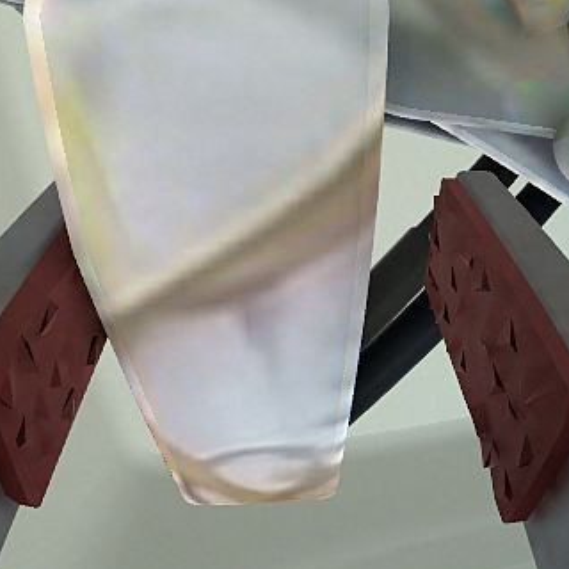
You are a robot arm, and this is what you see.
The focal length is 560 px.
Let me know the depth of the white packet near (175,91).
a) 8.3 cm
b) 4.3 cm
b) 4.3 cm

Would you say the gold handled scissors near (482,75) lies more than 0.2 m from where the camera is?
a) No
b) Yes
a) No

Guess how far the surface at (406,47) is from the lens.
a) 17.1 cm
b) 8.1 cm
b) 8.1 cm

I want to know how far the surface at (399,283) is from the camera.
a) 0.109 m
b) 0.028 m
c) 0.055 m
a) 0.109 m

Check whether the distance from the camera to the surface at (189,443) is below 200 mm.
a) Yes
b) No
a) Yes

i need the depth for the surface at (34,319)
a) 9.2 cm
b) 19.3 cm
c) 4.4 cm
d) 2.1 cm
c) 4.4 cm

